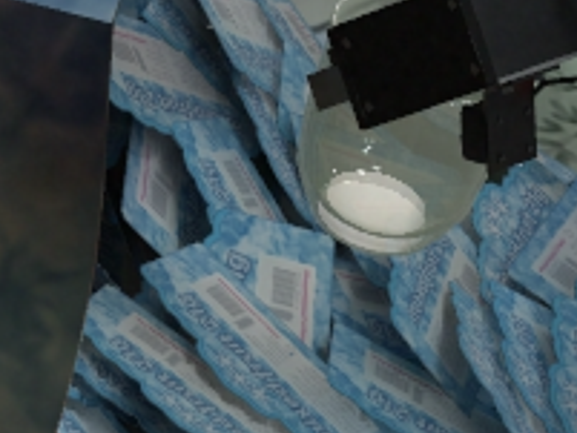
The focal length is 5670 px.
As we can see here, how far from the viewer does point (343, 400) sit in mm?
2655

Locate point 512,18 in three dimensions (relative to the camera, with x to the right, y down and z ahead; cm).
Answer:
(8.7, -7.7, 221.8)

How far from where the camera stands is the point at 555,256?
2.84 metres

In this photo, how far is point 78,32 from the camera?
244.3cm

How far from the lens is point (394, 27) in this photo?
2.23 meters

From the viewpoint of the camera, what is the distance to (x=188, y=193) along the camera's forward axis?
2.75m

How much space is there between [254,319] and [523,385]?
5.57 inches

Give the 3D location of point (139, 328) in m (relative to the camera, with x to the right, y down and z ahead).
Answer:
(-0.069, 0.052, 2.614)

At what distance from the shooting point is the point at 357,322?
2.74m

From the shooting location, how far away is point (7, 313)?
247.9 cm

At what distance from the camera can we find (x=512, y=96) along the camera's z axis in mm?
2303

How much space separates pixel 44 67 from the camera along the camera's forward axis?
8.031 feet

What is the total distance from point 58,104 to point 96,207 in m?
0.05

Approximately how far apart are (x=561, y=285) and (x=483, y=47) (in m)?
0.62

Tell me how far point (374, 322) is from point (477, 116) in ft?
1.50

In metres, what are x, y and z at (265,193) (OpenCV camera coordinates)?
(-0.011, -0.011, 2.775)

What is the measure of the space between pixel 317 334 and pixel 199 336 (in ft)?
0.32
